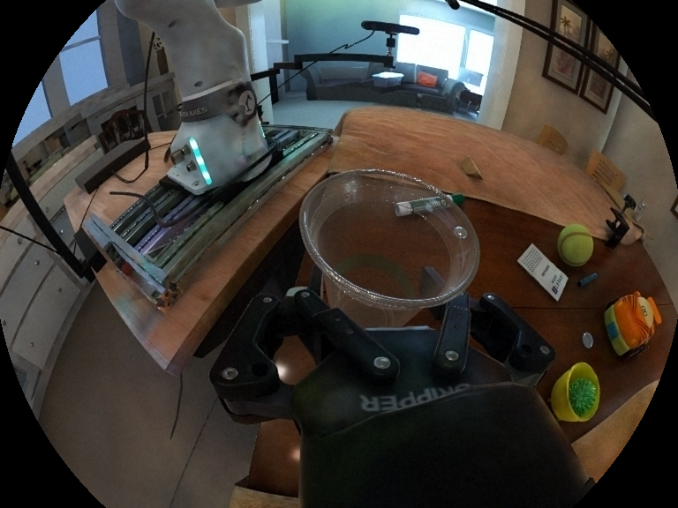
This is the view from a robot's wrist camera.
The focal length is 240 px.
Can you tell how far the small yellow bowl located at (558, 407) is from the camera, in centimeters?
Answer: 11.4 cm
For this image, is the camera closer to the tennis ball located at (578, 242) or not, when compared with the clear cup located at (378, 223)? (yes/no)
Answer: no
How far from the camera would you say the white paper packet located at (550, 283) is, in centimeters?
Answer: 22.0 cm
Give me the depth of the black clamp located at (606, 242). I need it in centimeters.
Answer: 27.8 cm
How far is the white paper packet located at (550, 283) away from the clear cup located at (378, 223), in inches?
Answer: 10.1 in
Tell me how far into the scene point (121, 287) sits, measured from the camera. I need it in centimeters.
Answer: 25.2 cm
